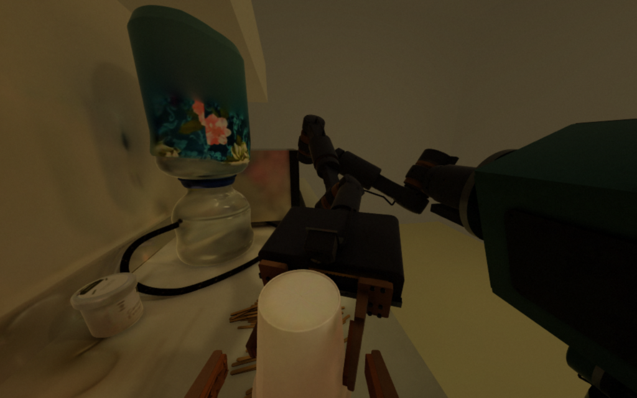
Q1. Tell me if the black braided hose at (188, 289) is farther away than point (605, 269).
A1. Yes

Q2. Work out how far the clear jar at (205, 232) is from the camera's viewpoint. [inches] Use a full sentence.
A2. The range from the camera to the clear jar at (205, 232) is 22.5 in.

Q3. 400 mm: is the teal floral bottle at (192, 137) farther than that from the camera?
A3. Yes

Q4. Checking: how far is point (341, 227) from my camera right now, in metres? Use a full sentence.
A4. The range from the camera to point (341, 227) is 0.217 m.

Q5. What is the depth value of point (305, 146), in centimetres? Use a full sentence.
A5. The z-distance from the camera to point (305, 146) is 60.5 cm.

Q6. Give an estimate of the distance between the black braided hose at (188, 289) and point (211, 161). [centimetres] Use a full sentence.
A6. Taking depth into account, the black braided hose at (188, 289) and point (211, 161) are 33.1 cm apart.

